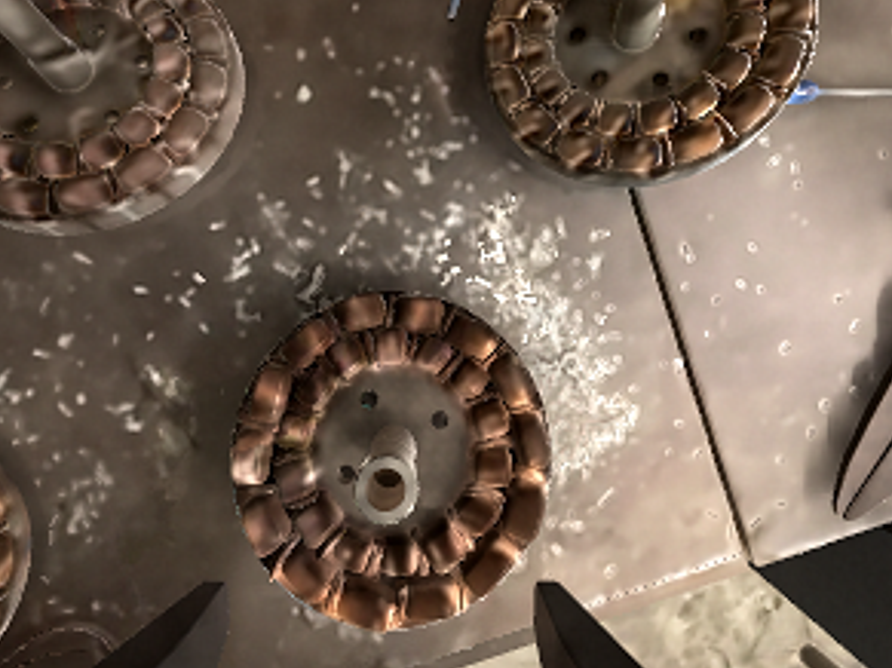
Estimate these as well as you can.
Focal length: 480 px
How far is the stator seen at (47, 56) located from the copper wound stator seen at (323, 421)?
0.182 m
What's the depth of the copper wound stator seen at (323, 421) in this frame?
0.207 m
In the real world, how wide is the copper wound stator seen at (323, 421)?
0.132 m
